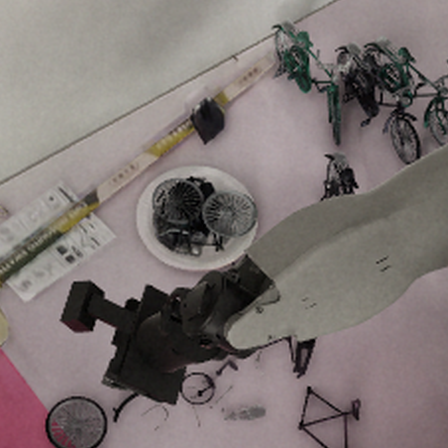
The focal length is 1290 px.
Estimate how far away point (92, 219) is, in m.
1.58
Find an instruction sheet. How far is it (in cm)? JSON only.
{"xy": [68, 258], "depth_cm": 155.6}
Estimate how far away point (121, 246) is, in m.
1.57
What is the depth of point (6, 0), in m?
1.33
